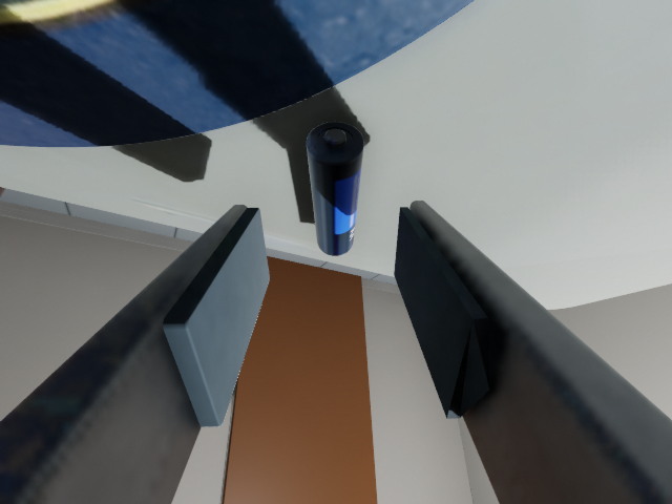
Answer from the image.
Find which of the spot at (334, 312) and the battery @ (333, 214) lies farther from the camera.
A) the battery @ (333, 214)
B) the spot at (334, 312)
B) the spot at (334, 312)

Give me the depth of the spot at (403, 274).
A) 71 millimeters
B) 37 millimeters
A) 71 millimeters

Is the spot at (379, 27) in excess of 100 millimeters from the lens?
A) No
B) Yes
A) No

Check whether the spot at (264, 112) lies at a greater depth than the spot at (362, 484).
A) Yes
B) No
B) No

How far is the spot at (362, 484) located from the battery @ (333, 214)?
A) 1959 millimeters
B) 1271 millimeters
A) 1959 millimeters

